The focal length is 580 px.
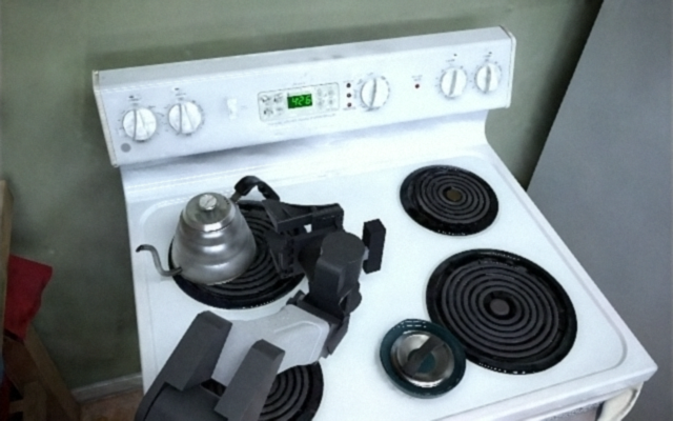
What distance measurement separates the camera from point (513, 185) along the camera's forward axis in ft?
3.821

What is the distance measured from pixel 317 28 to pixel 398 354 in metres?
0.622

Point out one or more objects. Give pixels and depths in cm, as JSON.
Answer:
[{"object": "stove knob", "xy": [189, 114], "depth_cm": 96.3}, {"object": "gooseneck kettle", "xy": [202, 257], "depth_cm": 91.3}, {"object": "dark teal round dish", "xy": [385, 349], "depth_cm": 88.1}]

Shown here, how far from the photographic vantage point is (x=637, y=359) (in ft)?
2.956

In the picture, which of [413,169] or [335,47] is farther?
[413,169]

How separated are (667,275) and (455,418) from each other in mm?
589

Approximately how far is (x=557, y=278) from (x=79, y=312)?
44.64 inches

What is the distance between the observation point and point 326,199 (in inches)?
43.94

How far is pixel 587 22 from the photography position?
1309mm

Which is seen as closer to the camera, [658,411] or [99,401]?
[658,411]

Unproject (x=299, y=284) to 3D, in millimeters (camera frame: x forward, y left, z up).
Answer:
(971, 62, -124)

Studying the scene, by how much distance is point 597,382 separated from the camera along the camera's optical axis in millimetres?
869

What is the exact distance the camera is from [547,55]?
1.341 m

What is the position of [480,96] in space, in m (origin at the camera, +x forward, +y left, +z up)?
(1.129, -0.279, 0.222)

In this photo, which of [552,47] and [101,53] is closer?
[101,53]

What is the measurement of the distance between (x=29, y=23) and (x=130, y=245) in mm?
394

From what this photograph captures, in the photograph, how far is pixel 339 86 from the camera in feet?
3.391

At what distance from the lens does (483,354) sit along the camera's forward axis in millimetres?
899
